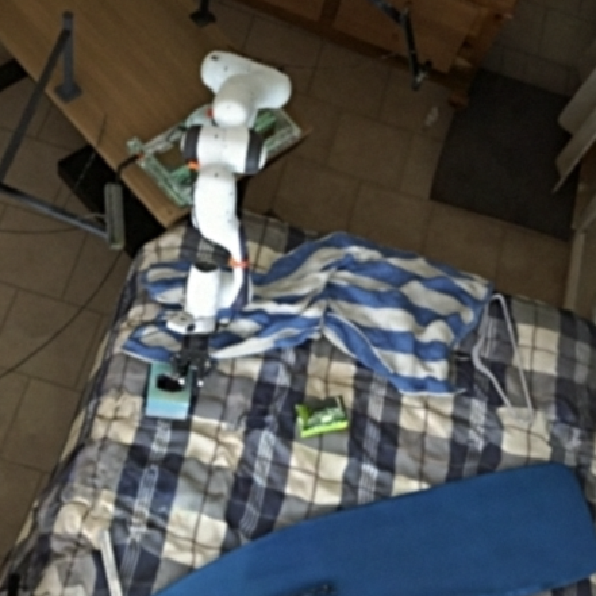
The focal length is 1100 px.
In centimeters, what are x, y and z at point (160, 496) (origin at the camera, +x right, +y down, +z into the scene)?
(-37.2, 53.6, 297.0)

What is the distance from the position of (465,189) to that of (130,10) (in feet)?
5.206

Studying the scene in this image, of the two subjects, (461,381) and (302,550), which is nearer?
(302,550)

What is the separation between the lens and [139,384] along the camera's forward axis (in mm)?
3127

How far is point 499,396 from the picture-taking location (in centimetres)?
328.4

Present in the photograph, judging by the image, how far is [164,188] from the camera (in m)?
3.317

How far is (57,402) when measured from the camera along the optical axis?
374.4 cm

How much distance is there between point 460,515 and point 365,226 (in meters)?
1.532

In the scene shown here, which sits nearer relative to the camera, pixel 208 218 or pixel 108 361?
pixel 208 218

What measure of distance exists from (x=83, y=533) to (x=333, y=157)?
6.693 feet

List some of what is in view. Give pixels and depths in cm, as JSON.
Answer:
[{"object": "long blue board", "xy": [537, 537], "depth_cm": 309.3}, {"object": "blue striped towel", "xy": [329, 291], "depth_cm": 334.4}, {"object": "teal tissue box", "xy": [170, 404], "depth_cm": 298.7}]

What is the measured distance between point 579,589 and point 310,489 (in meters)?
0.810

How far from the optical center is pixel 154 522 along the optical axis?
2.946m

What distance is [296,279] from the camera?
3.319m

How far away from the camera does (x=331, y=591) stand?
2892 millimetres

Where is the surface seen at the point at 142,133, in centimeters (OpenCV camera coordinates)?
(-47.9, -50.8, 340.5)

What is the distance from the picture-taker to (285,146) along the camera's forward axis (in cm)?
349.6
